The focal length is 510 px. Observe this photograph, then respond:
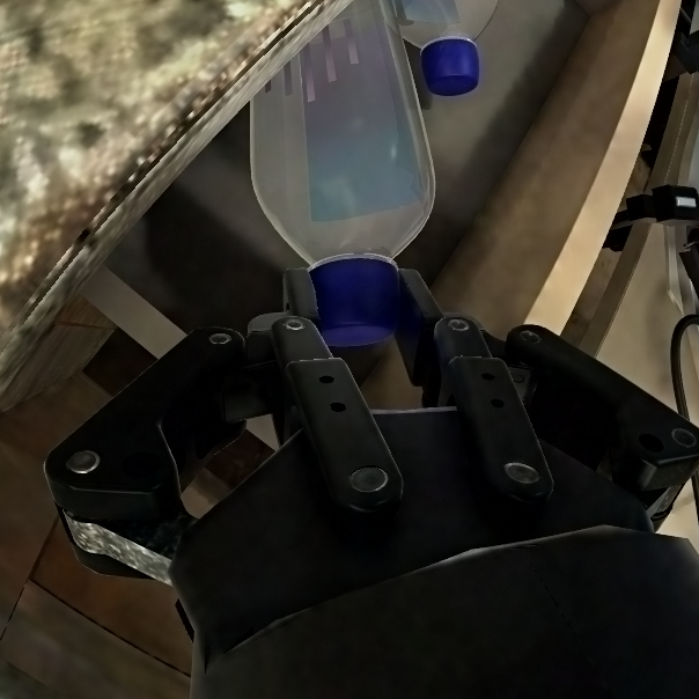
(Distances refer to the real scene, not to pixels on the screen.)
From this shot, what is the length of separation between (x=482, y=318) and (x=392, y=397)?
51 mm

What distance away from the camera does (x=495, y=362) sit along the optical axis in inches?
4.28

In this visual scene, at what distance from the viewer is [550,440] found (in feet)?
0.424

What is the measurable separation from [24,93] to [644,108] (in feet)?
0.863

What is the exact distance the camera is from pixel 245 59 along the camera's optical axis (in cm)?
10.0

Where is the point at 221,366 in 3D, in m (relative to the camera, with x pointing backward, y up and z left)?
(-0.111, -0.004, 0.028)

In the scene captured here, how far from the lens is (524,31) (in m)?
0.297

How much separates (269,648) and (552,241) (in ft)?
0.621

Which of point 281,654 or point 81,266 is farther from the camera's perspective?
point 81,266

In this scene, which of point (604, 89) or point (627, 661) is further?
point (604, 89)

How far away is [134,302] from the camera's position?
151mm

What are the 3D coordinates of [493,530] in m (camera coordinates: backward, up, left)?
(-0.077, -0.029, -0.024)

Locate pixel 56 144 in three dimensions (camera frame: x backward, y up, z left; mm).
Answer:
(-84, 41, 57)

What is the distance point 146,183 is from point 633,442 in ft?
0.377

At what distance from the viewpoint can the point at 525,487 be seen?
0.251 ft

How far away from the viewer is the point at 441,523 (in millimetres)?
78

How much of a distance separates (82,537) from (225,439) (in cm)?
4.7

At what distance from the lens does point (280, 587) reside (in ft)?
0.215

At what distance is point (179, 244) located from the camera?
21.7cm

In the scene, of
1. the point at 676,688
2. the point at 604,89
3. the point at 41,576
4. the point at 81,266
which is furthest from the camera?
the point at 604,89

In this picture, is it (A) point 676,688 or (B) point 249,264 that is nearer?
(A) point 676,688

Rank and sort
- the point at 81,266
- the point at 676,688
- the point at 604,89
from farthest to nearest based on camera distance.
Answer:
the point at 604,89, the point at 81,266, the point at 676,688
